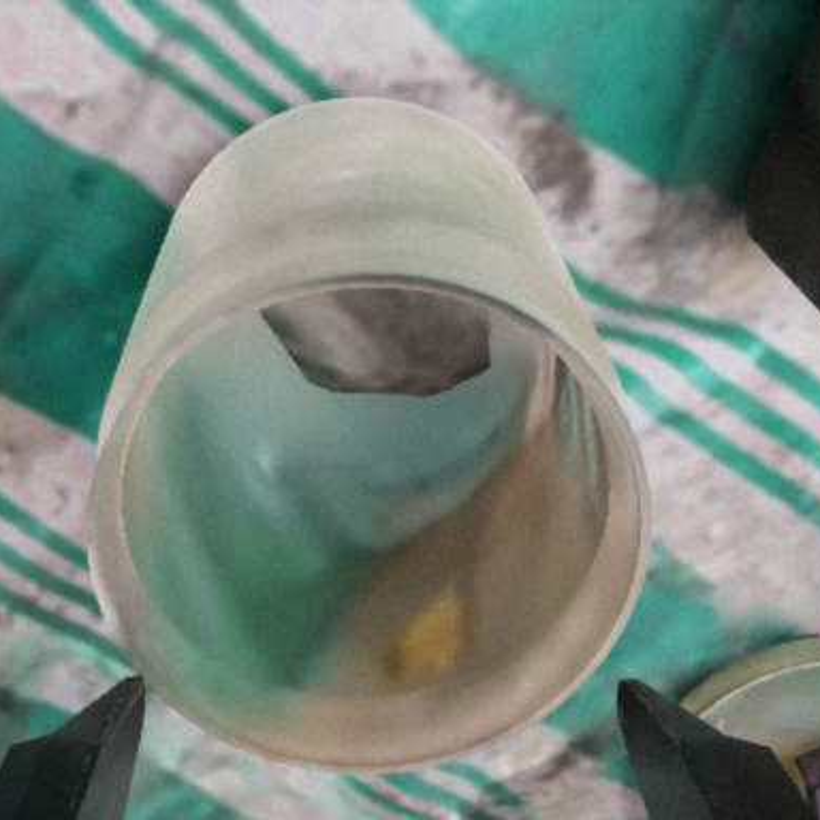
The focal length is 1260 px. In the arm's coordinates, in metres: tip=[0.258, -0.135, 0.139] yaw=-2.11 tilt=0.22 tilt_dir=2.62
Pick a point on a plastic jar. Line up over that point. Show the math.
Plastic jar: pixel (212, 562)
Where the gripper would land: (361, 318)
Gap right in the image ≈ -0.037 m
Gap up in the image ≈ -0.042 m
Image right, in the arm's axes = (cos(yaw), sin(yaw)) = (cos(-2.11), sin(-2.11)) = (-0.513, -0.858)
Image up, in the arm's axes = (-sin(yaw), cos(yaw)) = (0.858, -0.513)
Move = gap right * image right + gap up * image up = -0.037 * (-0.513, -0.858) + (-0.042) * (0.858, -0.513) = (-0.017, 0.053) m
Goal = tip + move = (0.258, -0.135) + (-0.017, 0.053) = (0.241, -0.082) m
Distance to move = sqrt((-0.017)^2 + 0.053^2) = 0.056 m
Already lined up (within 0.02 m)? 0.056 >= 0.02, so no
